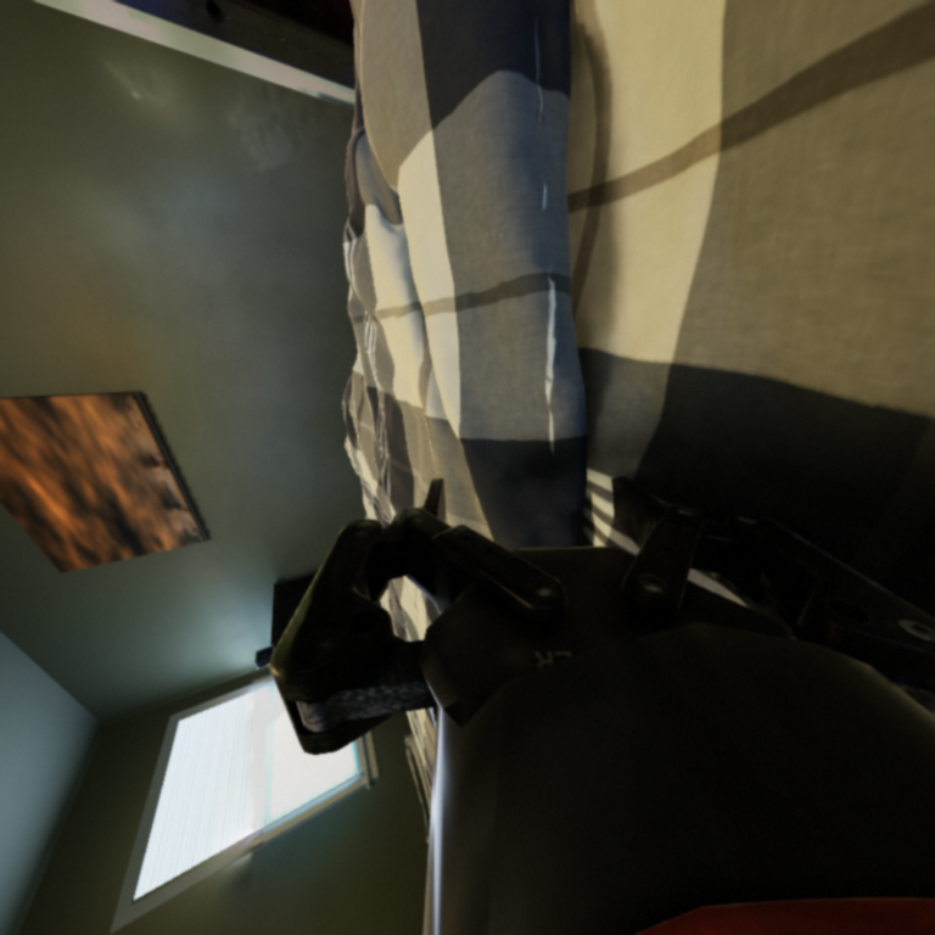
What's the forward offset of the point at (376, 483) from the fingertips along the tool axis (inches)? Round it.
11 in
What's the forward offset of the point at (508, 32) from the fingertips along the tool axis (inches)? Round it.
1 in
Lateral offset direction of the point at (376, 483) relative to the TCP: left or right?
left
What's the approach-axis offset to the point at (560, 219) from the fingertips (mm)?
17 mm
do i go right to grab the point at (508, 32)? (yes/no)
no
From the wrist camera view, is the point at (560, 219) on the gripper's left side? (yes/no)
no
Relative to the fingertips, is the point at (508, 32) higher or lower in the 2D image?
higher
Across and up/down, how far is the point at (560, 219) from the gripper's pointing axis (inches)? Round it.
right by 1 in; up by 5 in
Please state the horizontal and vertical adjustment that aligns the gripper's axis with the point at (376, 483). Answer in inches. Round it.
left by 7 in; down by 5 in
